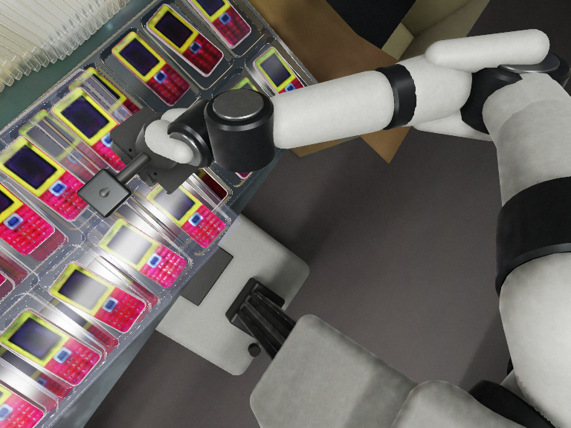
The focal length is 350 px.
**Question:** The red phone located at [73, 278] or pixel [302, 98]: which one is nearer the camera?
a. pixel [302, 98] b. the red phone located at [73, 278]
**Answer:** a

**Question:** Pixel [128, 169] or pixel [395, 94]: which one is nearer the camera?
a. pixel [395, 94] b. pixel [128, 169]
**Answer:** a

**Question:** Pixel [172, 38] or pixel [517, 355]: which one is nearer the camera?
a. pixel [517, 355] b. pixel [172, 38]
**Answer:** a

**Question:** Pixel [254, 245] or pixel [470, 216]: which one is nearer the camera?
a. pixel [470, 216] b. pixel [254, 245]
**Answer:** b

